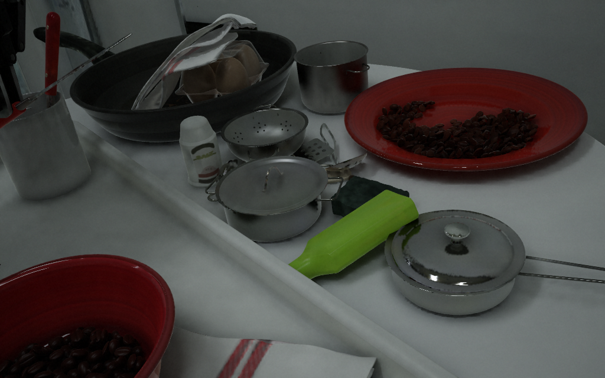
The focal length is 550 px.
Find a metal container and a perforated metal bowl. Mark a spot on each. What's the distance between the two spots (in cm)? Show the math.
Metal container: pixel (332, 62), depth ≈ 75.3 cm
Perforated metal bowl: pixel (281, 134), depth ≈ 64.4 cm
Gap across the image ≈ 12.8 cm
Depth gap = 75.3 - 64.4 = 10.9 cm
Distance = sqrt(gap across the image^2 + depth gap^2) = sqrt(12.8^2 + 10.9^2) = 16.8 cm
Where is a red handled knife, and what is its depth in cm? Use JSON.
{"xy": [20, 108], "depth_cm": 47.0}
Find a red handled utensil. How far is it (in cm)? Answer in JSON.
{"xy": [54, 39], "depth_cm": 57.8}
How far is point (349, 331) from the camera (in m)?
0.357
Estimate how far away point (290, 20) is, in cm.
103.2
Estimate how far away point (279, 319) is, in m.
0.402
